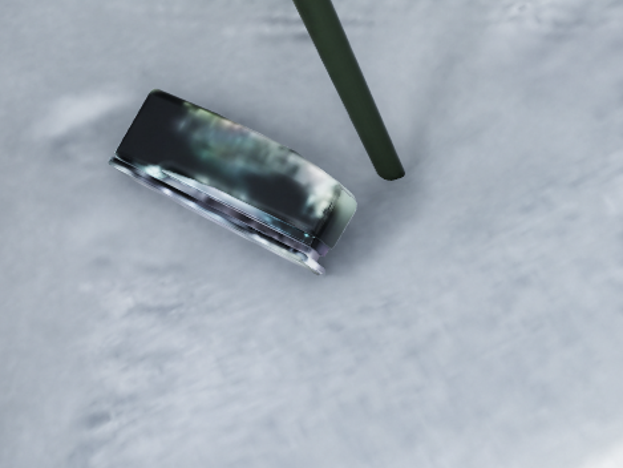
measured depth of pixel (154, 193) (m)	1.160
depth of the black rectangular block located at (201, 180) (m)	1.123
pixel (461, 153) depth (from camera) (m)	1.128
